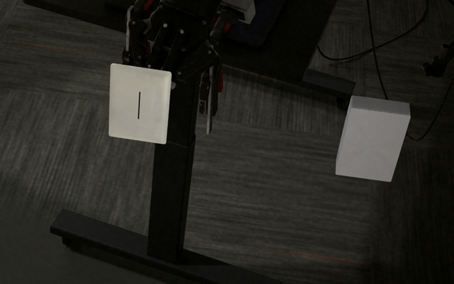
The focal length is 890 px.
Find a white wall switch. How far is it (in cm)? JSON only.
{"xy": [147, 104], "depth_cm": 112.9}
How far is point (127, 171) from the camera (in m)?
2.557
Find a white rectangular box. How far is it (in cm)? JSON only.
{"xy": [371, 130], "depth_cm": 112.1}
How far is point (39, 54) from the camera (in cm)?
290.9
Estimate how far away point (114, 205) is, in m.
2.454
